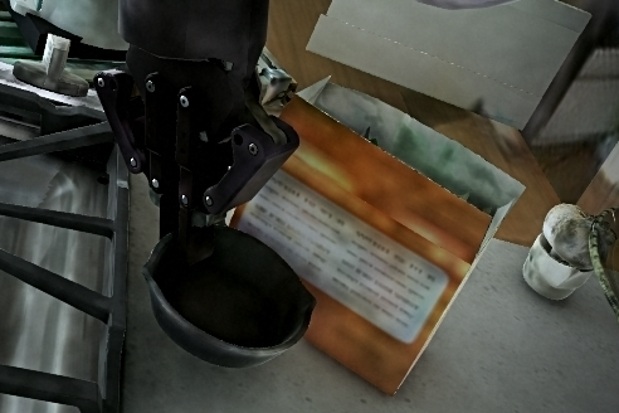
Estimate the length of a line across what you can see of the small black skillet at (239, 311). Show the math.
Actual size ~ 9.3 cm
Endpoints: (164, 236), (281, 353)
Apparent size = sqrt((281 - 164)**2 + (353 - 236)**2) = 165 px
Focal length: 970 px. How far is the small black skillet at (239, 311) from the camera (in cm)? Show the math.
Depth = focal length * actual size / apparent size = 970 * 9.3 / 165 = 54.7 cm
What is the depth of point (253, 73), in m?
0.47
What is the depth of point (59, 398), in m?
0.43
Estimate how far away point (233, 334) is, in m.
0.53
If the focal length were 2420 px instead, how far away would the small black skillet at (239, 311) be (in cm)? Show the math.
Depth = focal length * actual size / apparent size = 2420 * 9.3 / 165 = 136.4 cm
